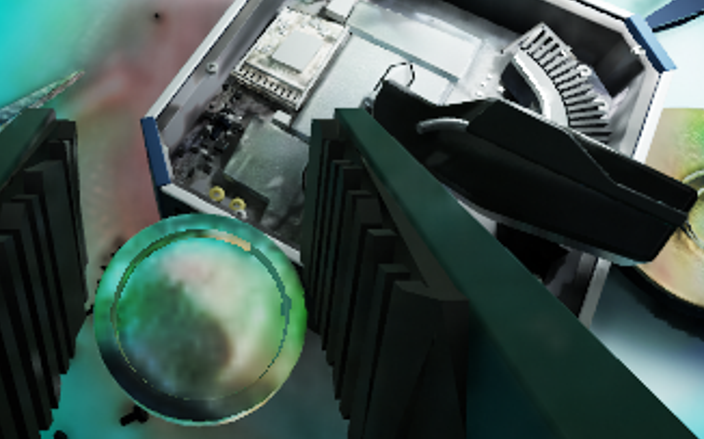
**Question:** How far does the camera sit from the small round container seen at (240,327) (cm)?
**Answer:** 8.3 cm

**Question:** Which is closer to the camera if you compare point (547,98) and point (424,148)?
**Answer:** Point (424,148)

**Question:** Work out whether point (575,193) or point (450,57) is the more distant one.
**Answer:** Point (450,57)

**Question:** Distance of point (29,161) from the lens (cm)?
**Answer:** 5.4 cm

